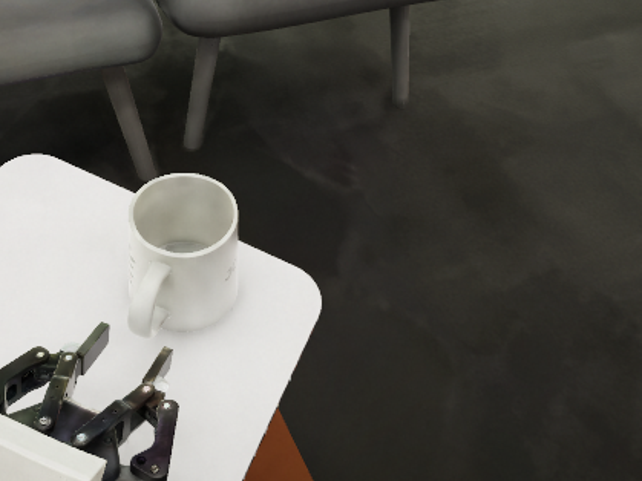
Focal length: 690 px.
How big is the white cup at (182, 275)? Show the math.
Real size ≈ 13.7 cm
Edge pixels: (182, 173), (182, 332)
Size in pixels = 332 − 173 = 159 px
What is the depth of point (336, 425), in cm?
121.7
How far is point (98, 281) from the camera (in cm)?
62.6
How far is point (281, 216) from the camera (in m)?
1.508
